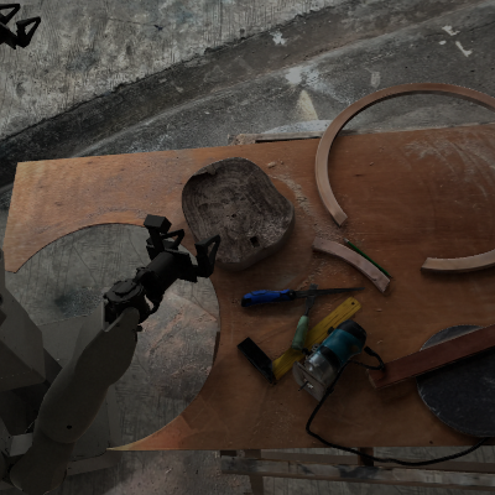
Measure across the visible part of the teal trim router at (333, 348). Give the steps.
True size ~ 21.1 cm
Endpoints: (298, 390), (356, 321)
Size in pixels = sqrt((356 - 298)**2 + (390 - 321)**2) = 90 px
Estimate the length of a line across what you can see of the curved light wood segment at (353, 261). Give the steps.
True size ~ 21.3 cm
Endpoints: (315, 238), (388, 284)
Size in pixels = sqrt((388 - 315)**2 + (284 - 238)**2) = 86 px
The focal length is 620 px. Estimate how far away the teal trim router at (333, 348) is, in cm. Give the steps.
Distance = focal length * true size / size in pixels = 620 * 21.1 / 90 = 145.4 cm
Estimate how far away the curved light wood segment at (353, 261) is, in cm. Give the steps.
Distance = focal length * true size / size in pixels = 620 * 21.3 / 86 = 153.6 cm
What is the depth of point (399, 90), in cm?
180.6
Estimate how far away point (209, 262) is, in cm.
115.4
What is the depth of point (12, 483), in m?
1.247
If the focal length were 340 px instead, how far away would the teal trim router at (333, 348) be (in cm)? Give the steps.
Distance = focal length * true size / size in pixels = 340 * 21.1 / 90 = 79.7 cm
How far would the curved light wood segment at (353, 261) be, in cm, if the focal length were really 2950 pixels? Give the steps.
Distance = focal length * true size / size in pixels = 2950 * 21.3 / 86 = 730.6 cm
